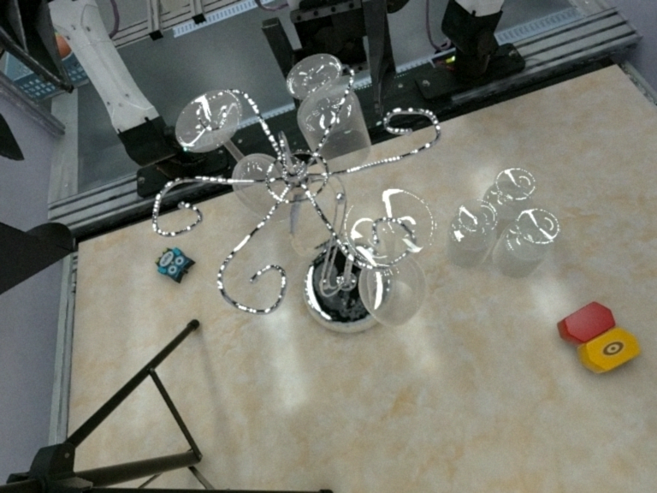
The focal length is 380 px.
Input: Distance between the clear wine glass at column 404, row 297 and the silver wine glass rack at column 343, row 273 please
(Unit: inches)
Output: approx. 9.9 inches
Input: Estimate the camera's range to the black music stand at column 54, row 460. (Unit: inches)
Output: approx. 12.9 inches
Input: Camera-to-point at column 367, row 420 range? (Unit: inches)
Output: approx. 21.1 inches
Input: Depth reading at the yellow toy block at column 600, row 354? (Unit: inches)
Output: approx. 19.1 inches
